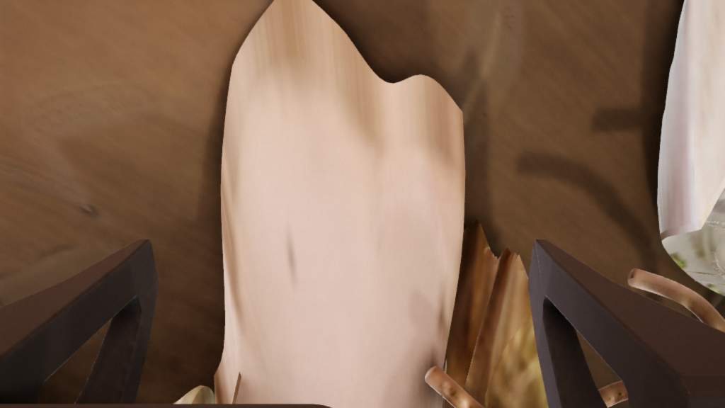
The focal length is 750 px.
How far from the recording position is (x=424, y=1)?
0.214 meters

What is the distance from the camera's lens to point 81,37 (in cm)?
19.5

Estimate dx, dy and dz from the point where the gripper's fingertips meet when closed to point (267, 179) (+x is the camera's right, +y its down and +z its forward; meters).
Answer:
(-0.022, -0.020, 0.034)

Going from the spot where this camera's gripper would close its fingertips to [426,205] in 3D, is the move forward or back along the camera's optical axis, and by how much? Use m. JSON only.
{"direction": "forward", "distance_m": 0.033}

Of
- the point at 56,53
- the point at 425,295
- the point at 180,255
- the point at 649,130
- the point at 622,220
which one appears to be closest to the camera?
the point at 56,53

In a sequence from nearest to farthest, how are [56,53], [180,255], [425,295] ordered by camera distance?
[56,53] < [425,295] < [180,255]

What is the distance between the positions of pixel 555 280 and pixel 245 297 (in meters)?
0.100

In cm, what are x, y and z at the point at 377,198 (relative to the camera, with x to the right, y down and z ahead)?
(0.4, -0.1, 21.2)

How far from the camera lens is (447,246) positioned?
21.6 cm

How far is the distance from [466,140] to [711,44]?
78mm

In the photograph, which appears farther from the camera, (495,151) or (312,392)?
(495,151)

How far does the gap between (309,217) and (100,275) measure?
0.254 ft

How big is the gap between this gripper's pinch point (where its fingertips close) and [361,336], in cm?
5.1

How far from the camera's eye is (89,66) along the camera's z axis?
7.87 inches

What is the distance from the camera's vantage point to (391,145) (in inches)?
8.17

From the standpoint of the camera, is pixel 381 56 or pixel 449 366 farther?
pixel 449 366

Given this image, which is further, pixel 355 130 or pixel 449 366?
pixel 449 366

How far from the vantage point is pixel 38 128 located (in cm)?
20.6

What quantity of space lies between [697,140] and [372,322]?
0.111 metres

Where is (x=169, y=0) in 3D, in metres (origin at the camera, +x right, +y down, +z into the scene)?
(-0.050, -0.053, 0.196)

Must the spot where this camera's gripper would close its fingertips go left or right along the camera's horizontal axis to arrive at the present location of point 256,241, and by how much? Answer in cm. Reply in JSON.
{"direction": "left", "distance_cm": 2.6}

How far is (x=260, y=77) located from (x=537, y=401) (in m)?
0.128

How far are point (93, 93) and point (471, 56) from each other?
109 mm

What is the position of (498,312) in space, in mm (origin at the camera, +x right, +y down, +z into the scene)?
(42, 33, 231)

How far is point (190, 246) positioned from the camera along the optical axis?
240 millimetres

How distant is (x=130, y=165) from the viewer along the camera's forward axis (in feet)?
0.719

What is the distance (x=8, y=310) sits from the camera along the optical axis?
5.01 inches
